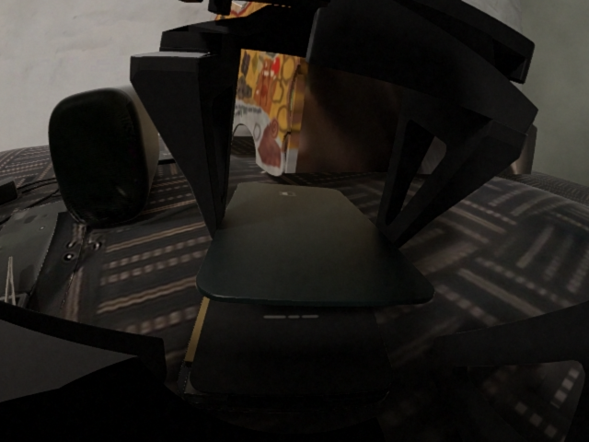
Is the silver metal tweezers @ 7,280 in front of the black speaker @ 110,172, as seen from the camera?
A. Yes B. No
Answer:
A
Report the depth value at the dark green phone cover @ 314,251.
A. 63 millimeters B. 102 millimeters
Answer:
B
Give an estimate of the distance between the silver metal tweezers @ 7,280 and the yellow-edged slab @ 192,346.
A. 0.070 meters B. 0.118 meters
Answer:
B
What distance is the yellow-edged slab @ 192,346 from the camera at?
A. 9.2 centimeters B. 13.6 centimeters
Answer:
A
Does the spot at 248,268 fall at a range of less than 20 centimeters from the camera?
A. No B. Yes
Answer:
B
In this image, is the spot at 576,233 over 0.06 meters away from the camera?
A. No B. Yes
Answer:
B
